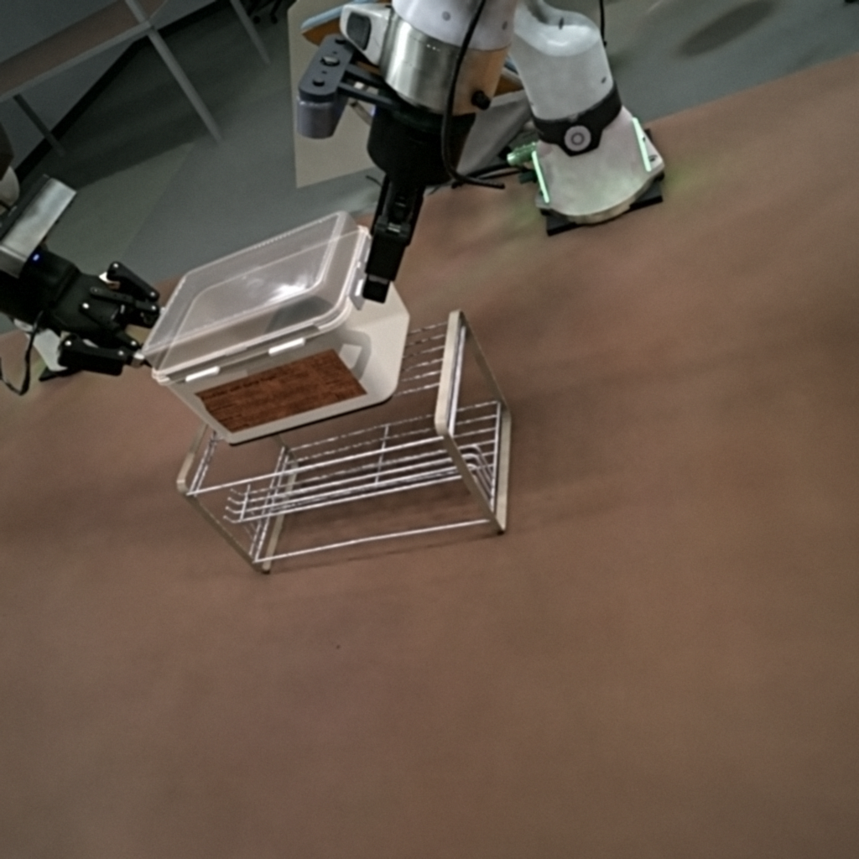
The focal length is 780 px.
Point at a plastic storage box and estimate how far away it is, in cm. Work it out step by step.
Position in the image: (228, 341)
Opposite edges: (166, 385), (397, 293)
Size in the image = √((397 - 166)² + (385 - 293)²) = 249 px
Physical size ≈ 23.9 cm
Depth = focal length · physical size / size in the image = 780 · 23.9 / 249 = 74.9 cm
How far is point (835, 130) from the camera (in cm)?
103.3
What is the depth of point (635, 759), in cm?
60.5
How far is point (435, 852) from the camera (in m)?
0.621
